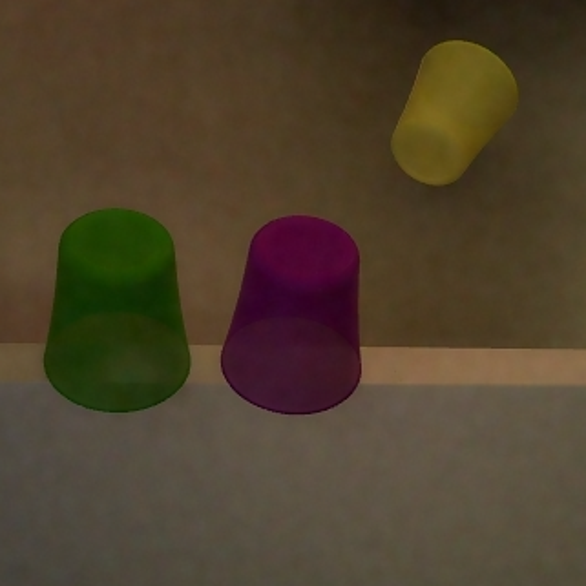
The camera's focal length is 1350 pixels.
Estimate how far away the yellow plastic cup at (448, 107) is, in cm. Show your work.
Real span ≈ 10.3 cm
Edges: (399, 166), (494, 54)
Apparent span = sqrt((494 - 399)^2 + (166 - 54)^2) = 147 px
Distance = focal length * real span / apparent span = 1350 * 10.3 / 147 = 94.6 cm
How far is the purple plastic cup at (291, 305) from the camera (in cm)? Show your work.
Real span ≈ 10.3 cm
Edges: (291, 215), (291, 413)
Apparent span = 413 - 215 = 198 px
Distance = focal length * real span / apparent span = 1350 * 10.3 / 198 = 70.2 cm
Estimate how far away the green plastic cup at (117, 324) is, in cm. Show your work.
Real span ≈ 10.3 cm
Edges: (117, 208), (117, 412)
Apparent span = 412 - 208 = 204 px
Distance = focal length * real span / apparent span = 1350 * 10.3 / 204 = 68.2 cm
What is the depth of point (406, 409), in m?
0.753
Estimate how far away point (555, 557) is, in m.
0.878
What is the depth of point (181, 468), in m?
0.765
